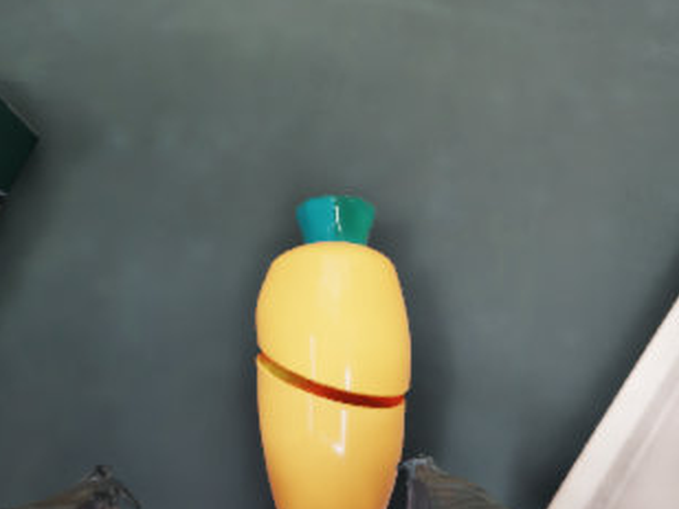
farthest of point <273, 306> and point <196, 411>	point <196, 411>
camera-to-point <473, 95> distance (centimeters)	19.1
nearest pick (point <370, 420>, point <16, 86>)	point <370, 420>
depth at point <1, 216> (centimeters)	18.6
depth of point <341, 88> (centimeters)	19.4
